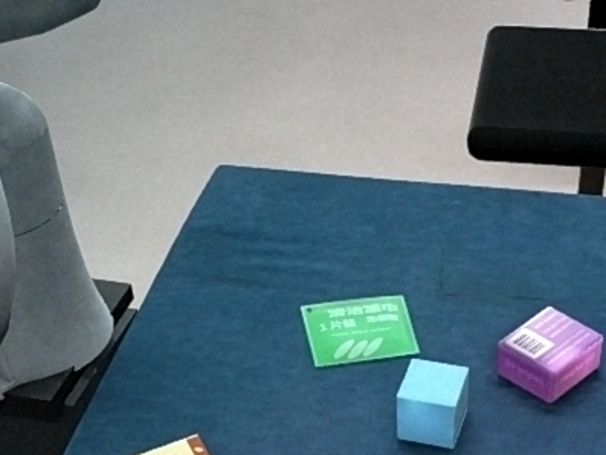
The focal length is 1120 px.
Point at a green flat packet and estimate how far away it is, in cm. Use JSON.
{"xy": [324, 324], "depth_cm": 104.2}
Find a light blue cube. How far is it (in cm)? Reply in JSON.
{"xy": [434, 403], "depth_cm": 89.5}
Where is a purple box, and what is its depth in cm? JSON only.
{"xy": [557, 347], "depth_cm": 96.3}
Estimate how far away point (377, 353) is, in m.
1.01
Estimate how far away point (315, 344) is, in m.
1.02
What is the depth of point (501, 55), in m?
2.03
